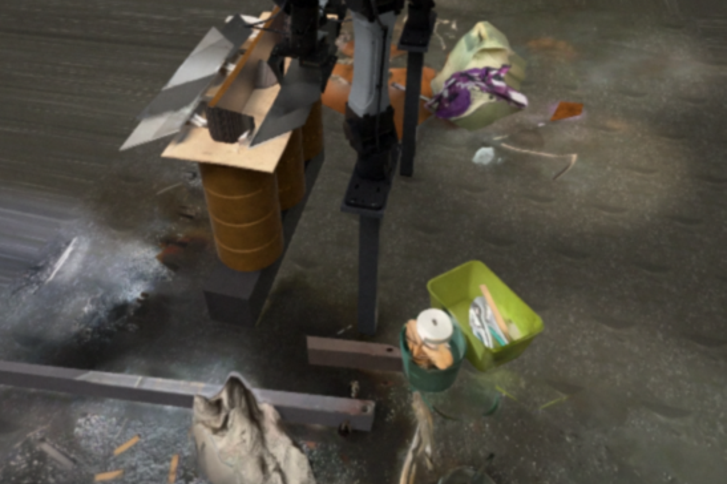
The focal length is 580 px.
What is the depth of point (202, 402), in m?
1.252
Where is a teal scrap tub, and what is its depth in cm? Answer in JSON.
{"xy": [421, 372], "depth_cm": 127.0}
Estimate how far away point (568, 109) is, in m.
2.118
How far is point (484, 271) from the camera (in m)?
1.434
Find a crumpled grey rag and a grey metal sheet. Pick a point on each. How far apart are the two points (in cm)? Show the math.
Crumpled grey rag: at (251, 439), depth ≈ 119.5 cm
Grey metal sheet: at (178, 100), depth ≈ 130.2 cm
Offset in the image plane ≈ 73.3 cm
Depth offset = 130.2 - 119.5 = 10.7 cm
Distance = √(offset in the image plane² + depth offset²) = √(73.3² + 10.7²) = 74.1 cm
